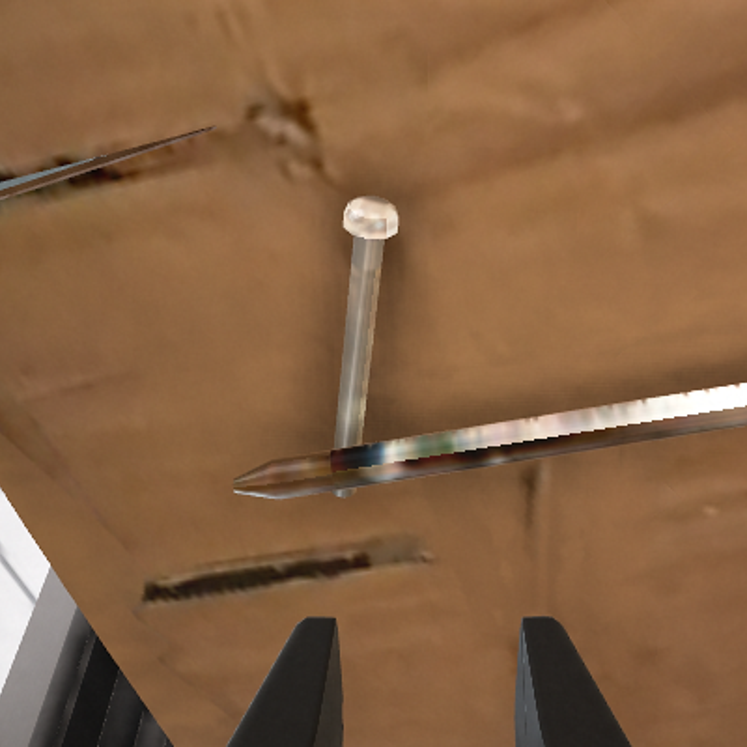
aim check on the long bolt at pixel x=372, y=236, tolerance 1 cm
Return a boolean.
False
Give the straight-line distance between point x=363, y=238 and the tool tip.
4.3 cm.
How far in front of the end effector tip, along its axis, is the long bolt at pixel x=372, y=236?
3.4 cm.
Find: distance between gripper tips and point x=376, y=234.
4.3 cm.
